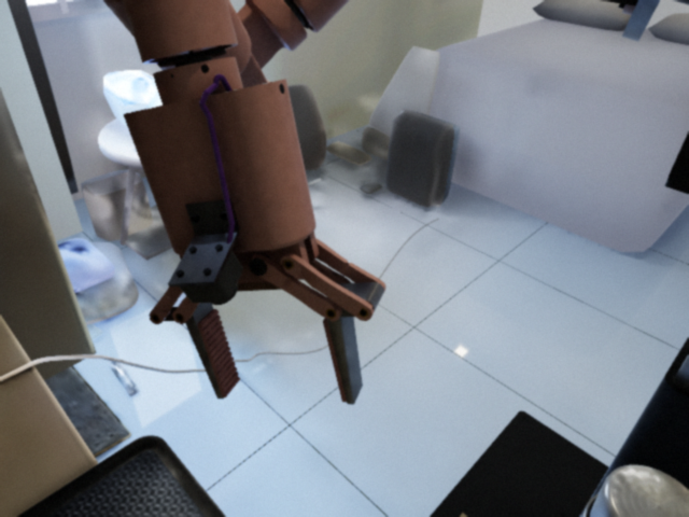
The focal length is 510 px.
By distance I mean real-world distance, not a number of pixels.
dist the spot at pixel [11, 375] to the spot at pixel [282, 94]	0.75 m.
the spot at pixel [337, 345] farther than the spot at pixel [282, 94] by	0.04 m.
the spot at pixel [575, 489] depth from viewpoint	1.06 m.
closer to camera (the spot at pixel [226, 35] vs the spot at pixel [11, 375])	The spot at pixel [226, 35].
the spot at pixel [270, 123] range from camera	0.24 m.
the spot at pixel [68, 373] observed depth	1.67 m.
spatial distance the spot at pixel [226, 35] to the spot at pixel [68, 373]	1.73 m.
